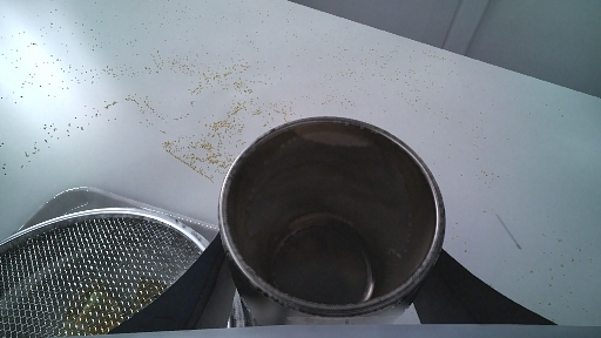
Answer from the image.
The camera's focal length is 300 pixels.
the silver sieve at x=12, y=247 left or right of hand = Left.
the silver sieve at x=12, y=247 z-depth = 203 mm.
